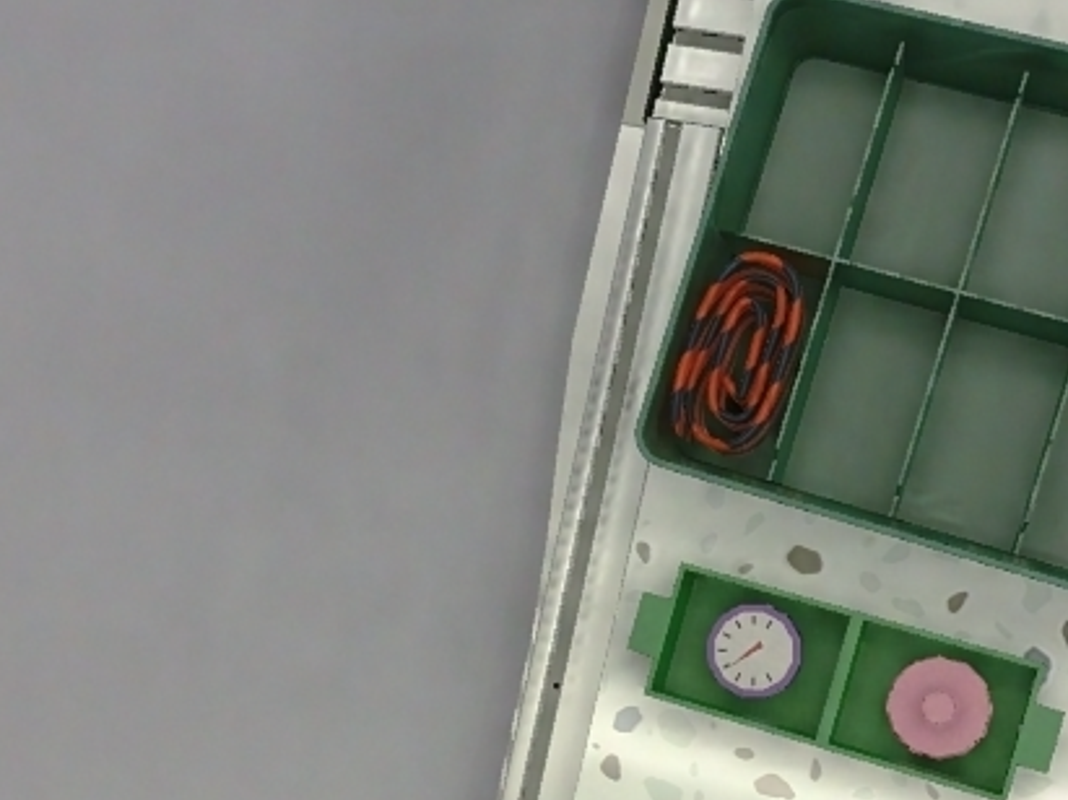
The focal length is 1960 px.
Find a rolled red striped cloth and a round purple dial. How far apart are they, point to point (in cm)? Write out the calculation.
Rolled red striped cloth: at (754, 284), depth ≈ 94.5 cm
Round purple dial: at (757, 648), depth ≈ 97.1 cm
Difference across the image ≈ 17.6 cm
Depth difference = 97.1 − 94.5 = 2.6 cm
Total distance = √(difference across the image² + depth difference²) = √(17.6² + 2.6²) = 17.8 cm
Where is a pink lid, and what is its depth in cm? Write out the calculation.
Position in the image: (936, 715)
Opposite edges: (904, 672), (974, 742)
Size in the image = √((974 − 904)² + (742 − 672)²) = 99 px
True size ≈ 4.6 cm
Depth = focal length × true size ÷ size in the image = 1960 × 4.6 ÷ 99 = 91.1 cm
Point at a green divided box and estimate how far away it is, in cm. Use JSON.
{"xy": [939, 190], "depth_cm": 97.9}
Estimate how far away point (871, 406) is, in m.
0.982
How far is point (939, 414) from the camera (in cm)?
97.4
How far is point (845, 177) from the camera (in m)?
0.992
